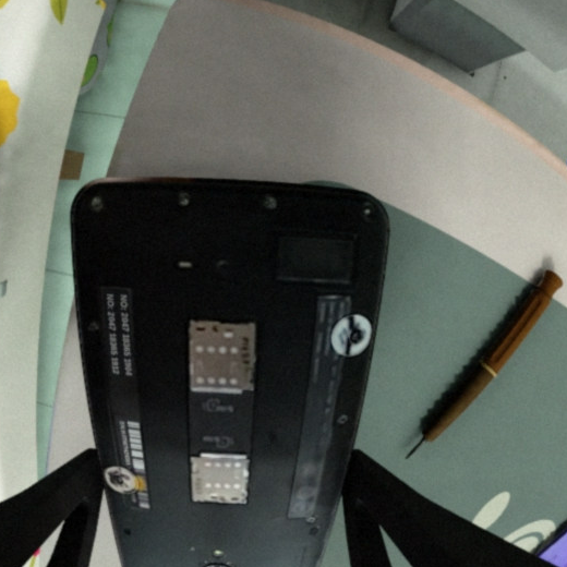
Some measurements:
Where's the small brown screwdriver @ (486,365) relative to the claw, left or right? Right
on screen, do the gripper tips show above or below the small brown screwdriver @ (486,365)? Below
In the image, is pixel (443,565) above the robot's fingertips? No
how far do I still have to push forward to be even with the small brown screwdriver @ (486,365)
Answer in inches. Approx. 1.2 in
